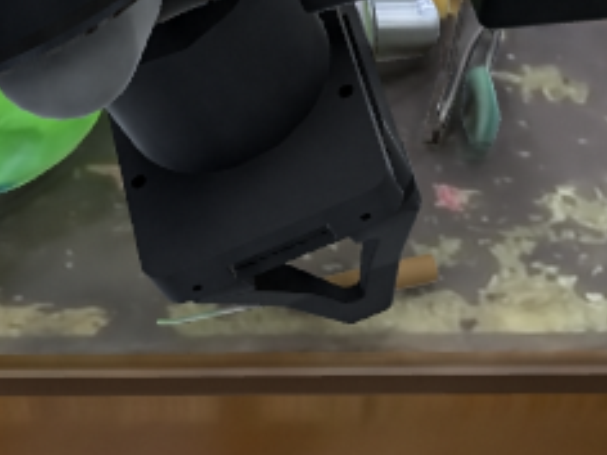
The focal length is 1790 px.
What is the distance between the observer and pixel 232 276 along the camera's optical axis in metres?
0.437

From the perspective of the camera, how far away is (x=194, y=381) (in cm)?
56.3

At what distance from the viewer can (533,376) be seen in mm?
561

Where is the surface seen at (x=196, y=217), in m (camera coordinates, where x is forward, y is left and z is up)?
(0.437, 0.026, 0.002)

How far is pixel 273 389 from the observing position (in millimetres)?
560

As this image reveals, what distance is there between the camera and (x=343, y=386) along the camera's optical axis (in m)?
0.560

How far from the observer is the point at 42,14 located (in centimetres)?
28.3

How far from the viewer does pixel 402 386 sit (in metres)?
0.560

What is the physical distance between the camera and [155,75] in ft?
1.345

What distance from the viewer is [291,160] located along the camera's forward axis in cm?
43.5
